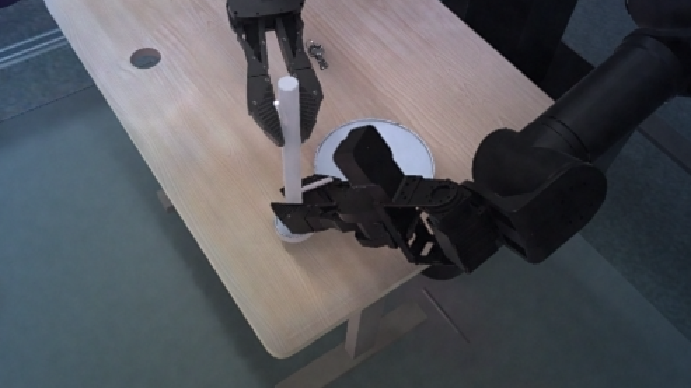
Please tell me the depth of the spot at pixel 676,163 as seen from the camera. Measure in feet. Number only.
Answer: 5.7
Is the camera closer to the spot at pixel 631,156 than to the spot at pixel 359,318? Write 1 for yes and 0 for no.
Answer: 0
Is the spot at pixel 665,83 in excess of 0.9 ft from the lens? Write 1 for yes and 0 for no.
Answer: 1
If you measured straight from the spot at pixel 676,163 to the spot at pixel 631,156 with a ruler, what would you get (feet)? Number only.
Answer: 0.4
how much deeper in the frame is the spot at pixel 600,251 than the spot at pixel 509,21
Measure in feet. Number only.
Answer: 1.1
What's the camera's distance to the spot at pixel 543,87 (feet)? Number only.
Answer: 4.7
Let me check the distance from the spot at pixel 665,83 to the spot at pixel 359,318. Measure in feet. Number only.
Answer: 2.3
